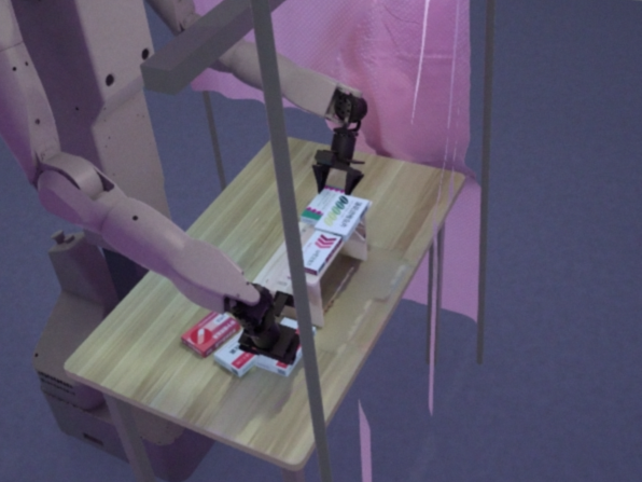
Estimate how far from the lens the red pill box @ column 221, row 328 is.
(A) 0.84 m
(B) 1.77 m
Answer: B
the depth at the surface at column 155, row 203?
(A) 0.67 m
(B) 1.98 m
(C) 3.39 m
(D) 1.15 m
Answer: B
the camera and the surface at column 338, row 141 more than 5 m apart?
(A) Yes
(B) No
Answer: B
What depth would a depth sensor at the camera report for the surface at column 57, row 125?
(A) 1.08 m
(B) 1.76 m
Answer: B
